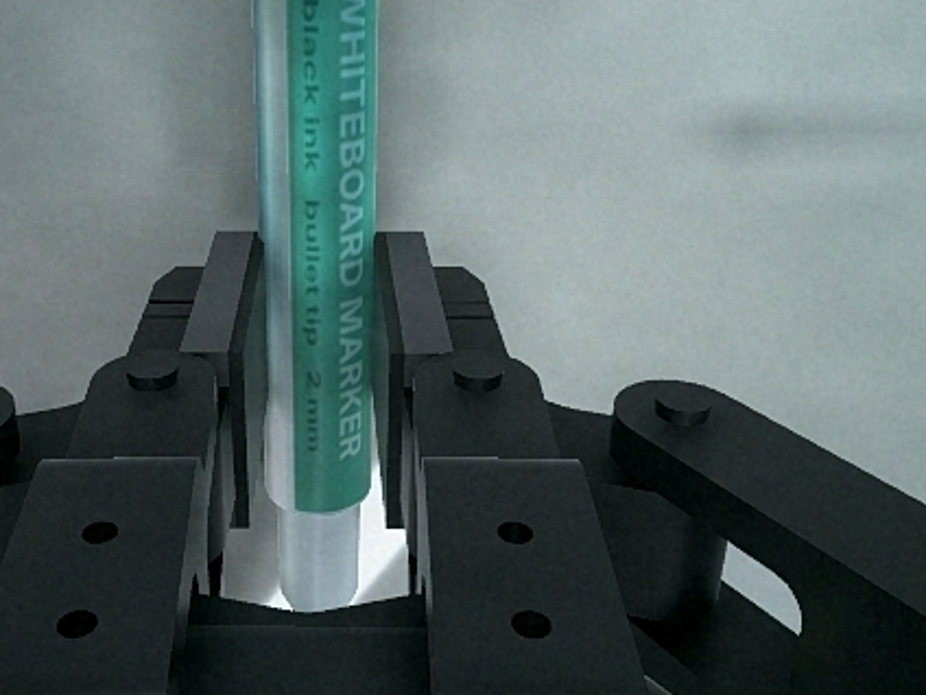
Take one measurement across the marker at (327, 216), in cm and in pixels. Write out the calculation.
Real span: about 1.5 cm
Edge pixels: (258, 216), (375, 216)
Apparent span = 375 - 258 = 117 px
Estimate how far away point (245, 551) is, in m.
0.190
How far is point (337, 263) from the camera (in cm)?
13.6
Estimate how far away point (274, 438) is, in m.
0.149
